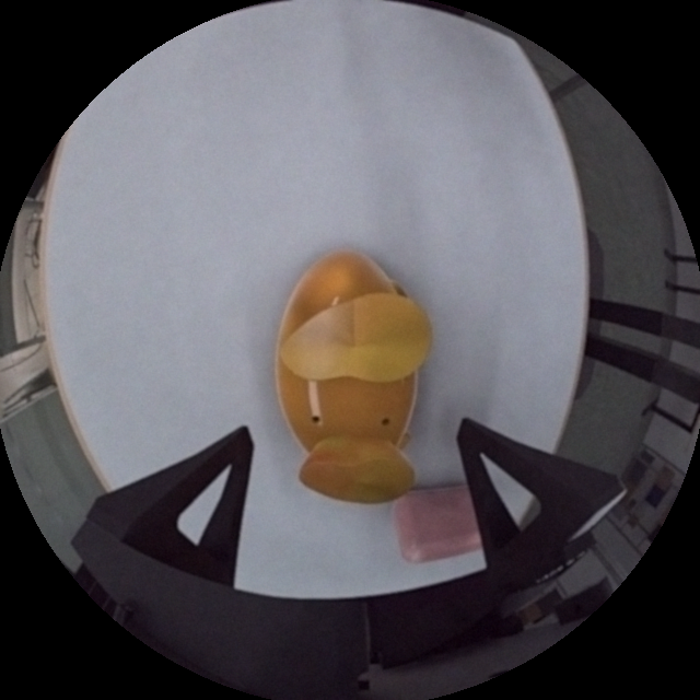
The z-distance from the camera to the yellow soap dish near (352, 330) is 7.6 cm.
From where the picture was taken, pixel (163, 277) is about 11.7 cm away.
In camera coordinates, pixel (401, 190) has a depth of 11.5 cm.
Out of pixel (512, 243) and pixel (251, 140), closest to the camera is pixel (251, 140).
